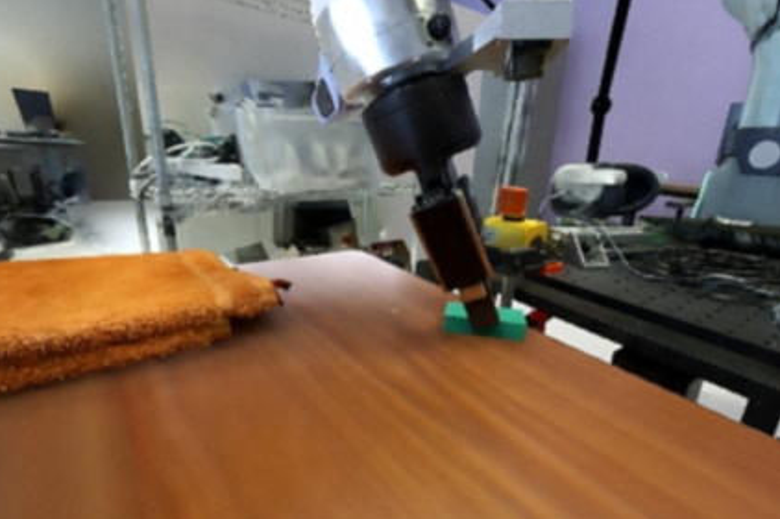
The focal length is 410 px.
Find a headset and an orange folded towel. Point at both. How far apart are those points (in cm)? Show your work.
Headset: at (638, 189), depth: about 72.1 cm
Orange folded towel: at (130, 314), depth: about 23.6 cm
Offset across the image: about 57.9 cm
Depth offset = 72.1 - 23.6 = 48.5 cm
Distance = sqrt(offset across the image^2 + depth offset^2) = sqrt(57.9^2 + 48.5^2) = 75.5 cm
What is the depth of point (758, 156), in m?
0.497
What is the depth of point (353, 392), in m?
0.232
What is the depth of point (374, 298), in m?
0.370
